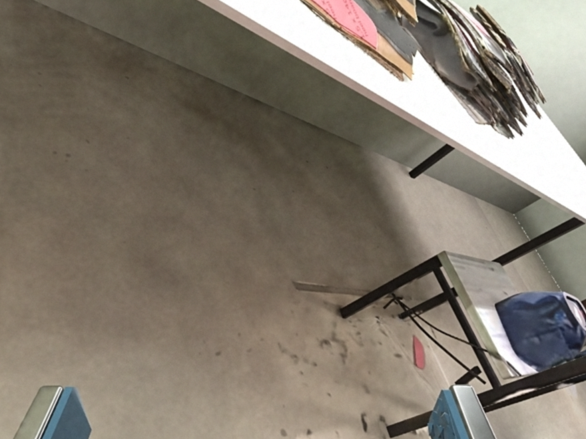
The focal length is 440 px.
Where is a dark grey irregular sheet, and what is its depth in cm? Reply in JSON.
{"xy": [439, 58], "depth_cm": 94.2}
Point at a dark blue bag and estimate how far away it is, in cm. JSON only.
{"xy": [533, 327], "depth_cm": 115.5}
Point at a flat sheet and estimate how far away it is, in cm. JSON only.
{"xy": [343, 4], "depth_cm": 65.1}
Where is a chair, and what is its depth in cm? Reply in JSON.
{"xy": [477, 291], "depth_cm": 122.2}
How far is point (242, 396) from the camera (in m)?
1.06
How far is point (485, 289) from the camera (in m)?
1.26
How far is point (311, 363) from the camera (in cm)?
126.3
